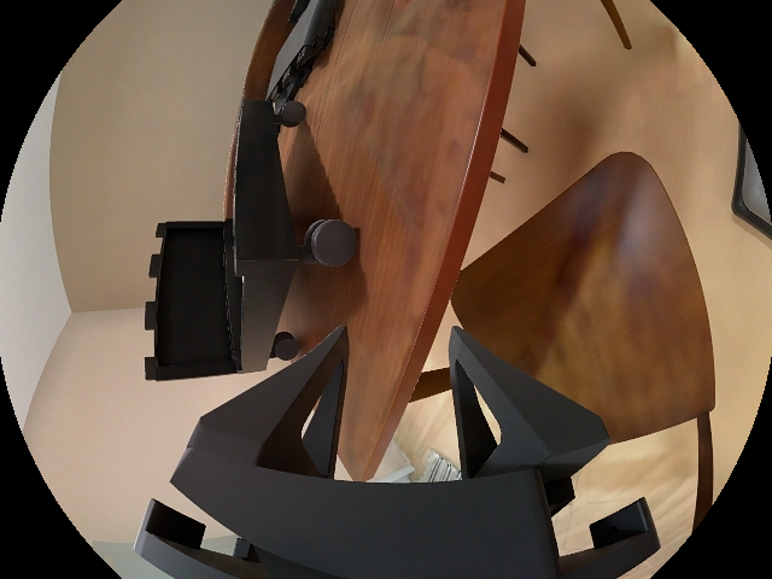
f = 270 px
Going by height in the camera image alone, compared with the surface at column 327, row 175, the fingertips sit lower.
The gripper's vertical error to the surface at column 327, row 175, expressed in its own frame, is 3cm up.
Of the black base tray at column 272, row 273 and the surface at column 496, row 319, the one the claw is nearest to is the black base tray at column 272, row 273.
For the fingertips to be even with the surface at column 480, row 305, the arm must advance 32cm.
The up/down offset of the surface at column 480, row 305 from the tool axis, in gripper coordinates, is 20cm down.
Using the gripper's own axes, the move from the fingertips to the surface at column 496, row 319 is 19cm to the right, 21cm down and 28cm forward.
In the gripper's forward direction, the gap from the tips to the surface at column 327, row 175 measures 26cm.
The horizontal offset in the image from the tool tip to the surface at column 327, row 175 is 9cm to the left.
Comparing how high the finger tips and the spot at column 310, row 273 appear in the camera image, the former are lower.
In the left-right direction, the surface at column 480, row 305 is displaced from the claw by 16cm to the right.
